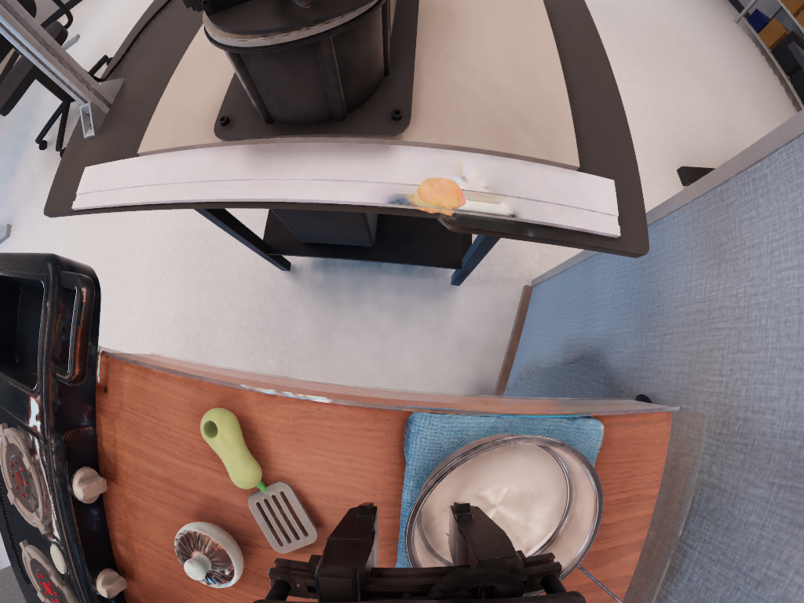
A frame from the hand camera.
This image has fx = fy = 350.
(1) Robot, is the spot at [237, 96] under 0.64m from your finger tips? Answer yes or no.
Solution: yes
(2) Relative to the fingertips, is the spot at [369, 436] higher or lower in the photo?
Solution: higher
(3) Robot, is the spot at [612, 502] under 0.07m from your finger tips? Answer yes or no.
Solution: no
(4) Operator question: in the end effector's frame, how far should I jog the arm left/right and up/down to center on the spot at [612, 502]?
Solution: right 0.127m, down 0.023m
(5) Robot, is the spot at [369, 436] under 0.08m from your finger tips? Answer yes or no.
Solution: yes
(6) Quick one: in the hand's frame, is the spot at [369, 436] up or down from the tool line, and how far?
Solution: up 0.033m
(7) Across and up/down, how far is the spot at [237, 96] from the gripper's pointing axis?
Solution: left 0.112m, up 0.237m
